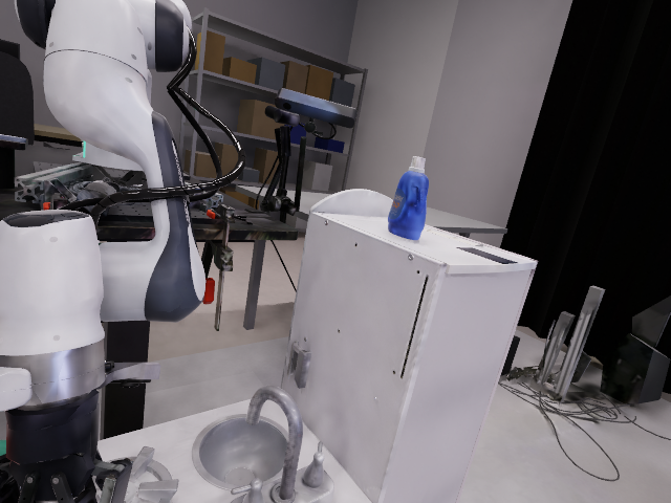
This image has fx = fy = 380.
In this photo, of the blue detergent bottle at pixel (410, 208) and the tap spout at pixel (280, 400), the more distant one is the blue detergent bottle.
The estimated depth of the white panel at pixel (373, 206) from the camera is 781 millimetres.
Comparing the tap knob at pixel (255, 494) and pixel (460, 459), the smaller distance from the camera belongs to the tap knob at pixel (255, 494).
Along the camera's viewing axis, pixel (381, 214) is 800 millimetres out.
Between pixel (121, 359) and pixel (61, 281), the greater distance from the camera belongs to pixel (121, 359).
